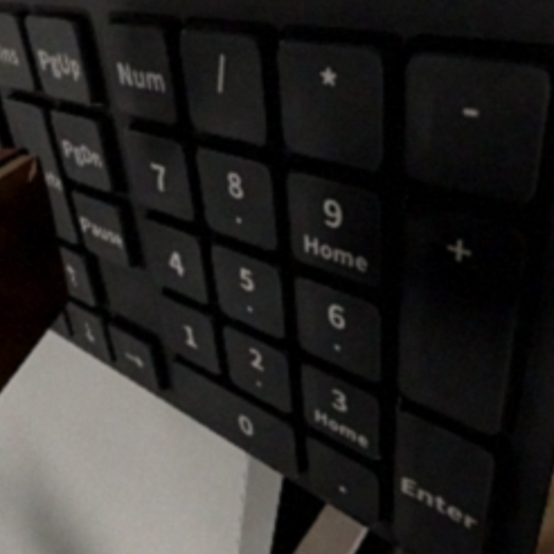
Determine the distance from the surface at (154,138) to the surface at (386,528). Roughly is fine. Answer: It comes to 9 centimetres.
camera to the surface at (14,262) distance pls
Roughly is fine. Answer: Estimated at 7 centimetres.
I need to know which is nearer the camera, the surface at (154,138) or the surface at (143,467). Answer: The surface at (154,138) is closest.
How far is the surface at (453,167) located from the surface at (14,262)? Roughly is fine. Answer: ~5 centimetres
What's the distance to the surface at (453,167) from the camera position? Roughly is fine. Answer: Looks like 6 centimetres.
